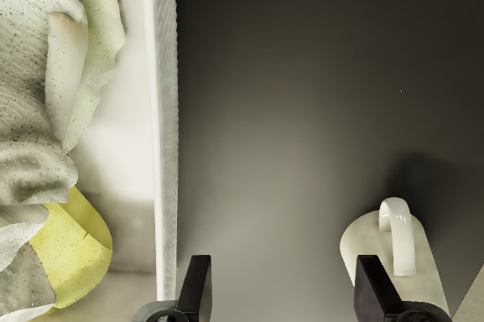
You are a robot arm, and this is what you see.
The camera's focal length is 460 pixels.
pixel (x=86, y=101) forward offset from the jaw tips along the approach axis: 7 inches
lateral and vertical TCP move to pixel (x=86, y=101): Left by 5 inches, then up by 1 inch
pixel (x=406, y=104) from gripper fingertips: 10 inches
fingertips → pixel (x=354, y=213): 11 inches
